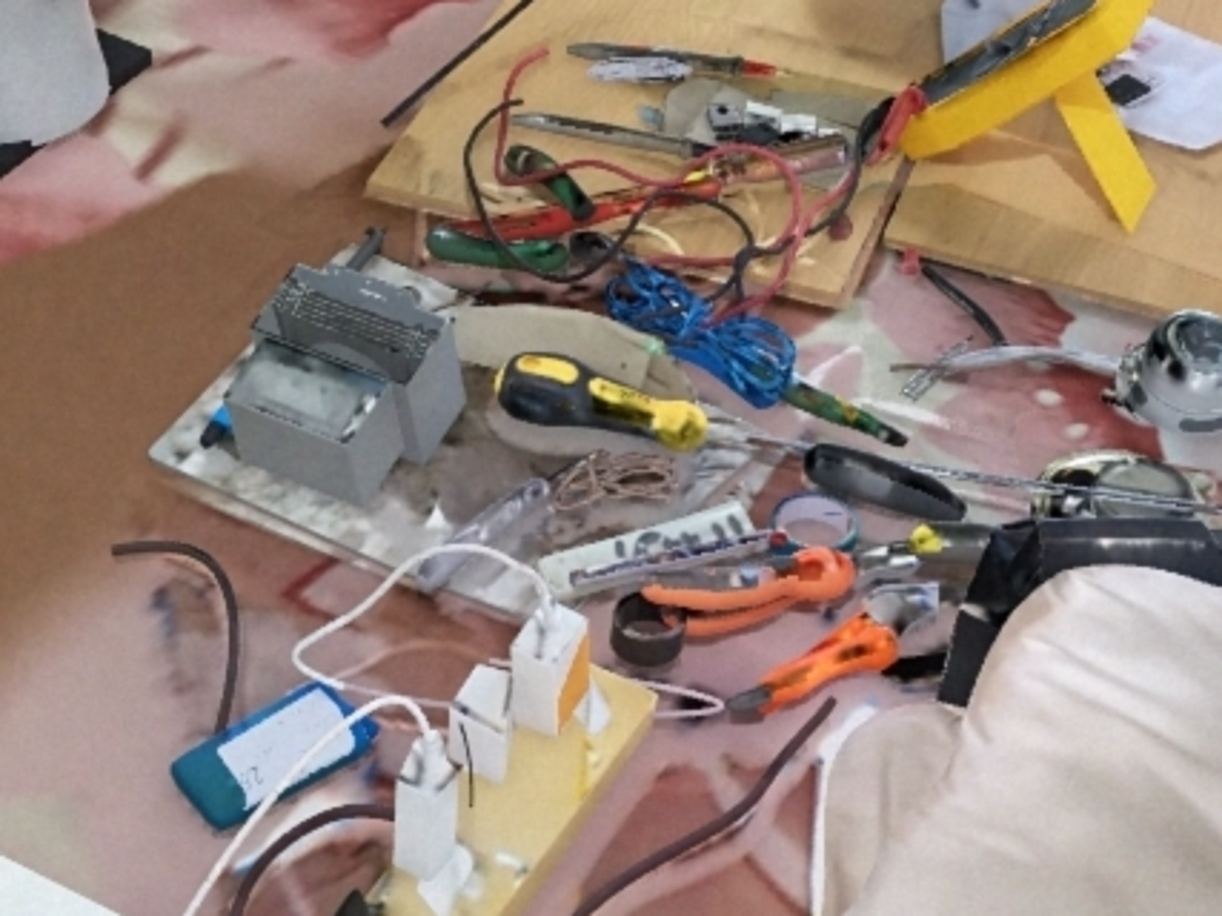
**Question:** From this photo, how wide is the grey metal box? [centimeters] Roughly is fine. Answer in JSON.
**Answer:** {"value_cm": 12}

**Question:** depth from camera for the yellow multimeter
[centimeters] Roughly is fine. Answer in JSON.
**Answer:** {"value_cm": 172}

